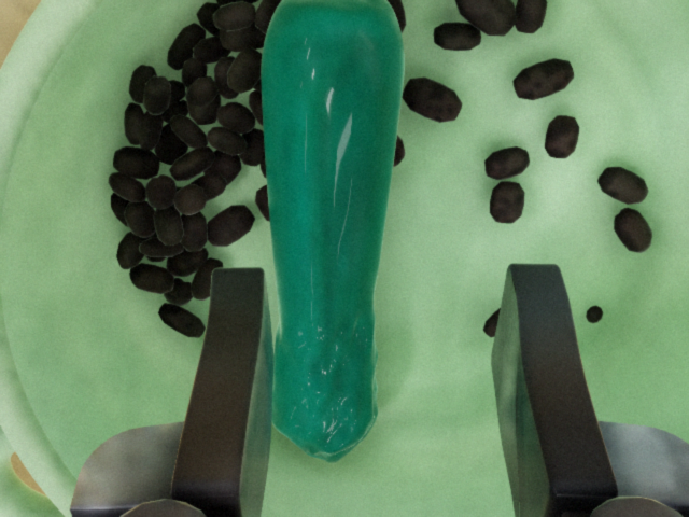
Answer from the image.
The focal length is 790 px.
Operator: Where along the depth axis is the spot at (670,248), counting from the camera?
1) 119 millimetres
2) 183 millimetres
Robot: 2) 183 millimetres
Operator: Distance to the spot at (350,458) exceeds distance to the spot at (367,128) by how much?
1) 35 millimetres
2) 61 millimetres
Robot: 2) 61 millimetres
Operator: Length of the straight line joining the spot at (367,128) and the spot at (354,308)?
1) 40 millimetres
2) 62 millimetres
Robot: 1) 40 millimetres
